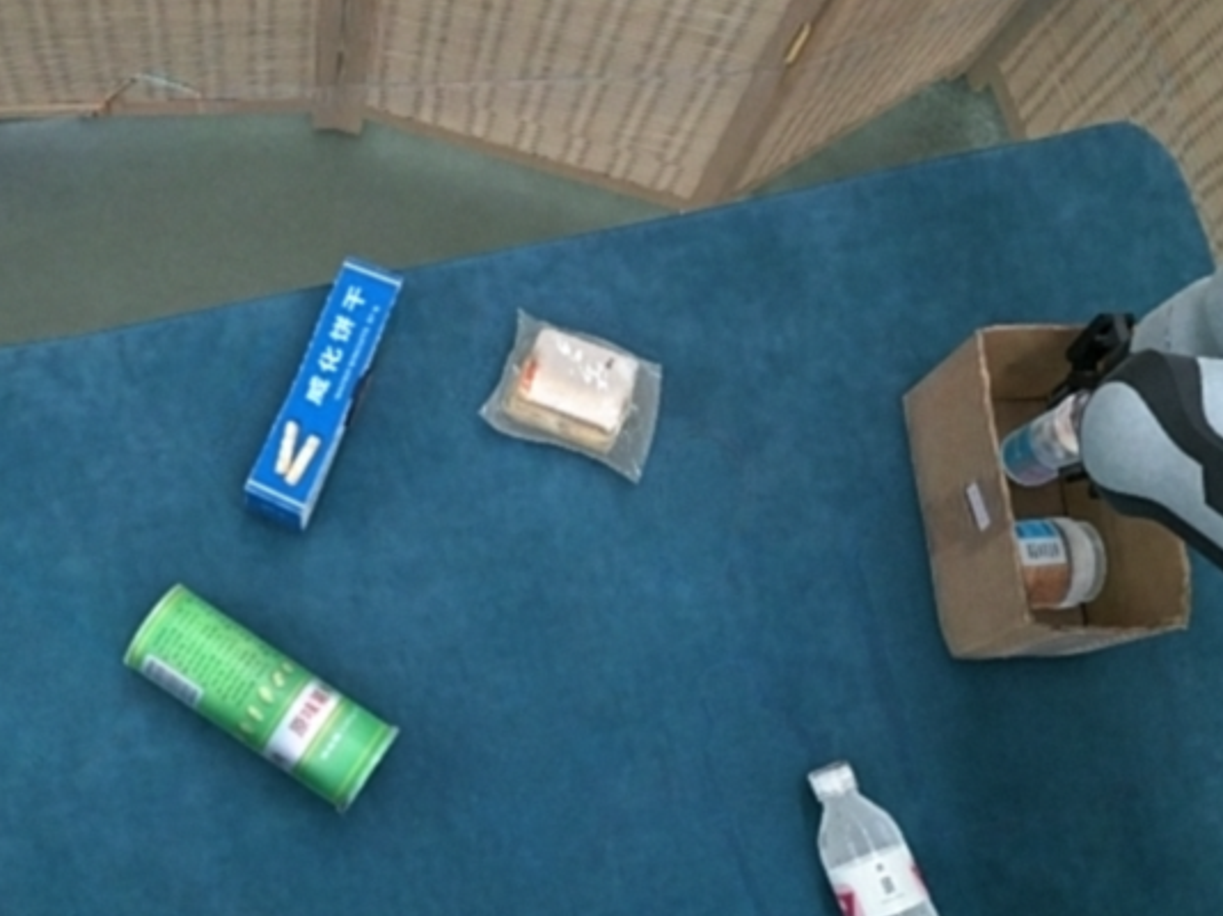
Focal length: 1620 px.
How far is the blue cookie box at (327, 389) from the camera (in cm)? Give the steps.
Actual size: about 21.1 cm
Edges: (271, 517), (380, 270)
Size in the image = sqrt((380 - 271)^2 + (517 - 270)^2) = 270 px
Distance = focal length * actual size / size in the image = 1620 * 21.1 / 270 = 126.6 cm
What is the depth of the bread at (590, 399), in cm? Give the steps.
Actual size: about 12.7 cm
Edges: (504, 367), (654, 424)
Size in the image = sqrt((654 - 504)^2 + (424 - 367)^2) = 160 px
Distance = focal length * actual size / size in the image = 1620 * 12.7 / 160 = 128.6 cm
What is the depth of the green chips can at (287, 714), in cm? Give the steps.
Actual size: about 18.6 cm
Edges: (146, 619), (364, 767)
Size in the image = sqrt((364 - 146)^2 + (767 - 619)^2) = 263 px
Distance = focal length * actual size / size in the image = 1620 * 18.6 / 263 = 114.6 cm
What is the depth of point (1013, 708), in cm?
129.5
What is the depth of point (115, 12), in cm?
187.7
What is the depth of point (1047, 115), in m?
2.178
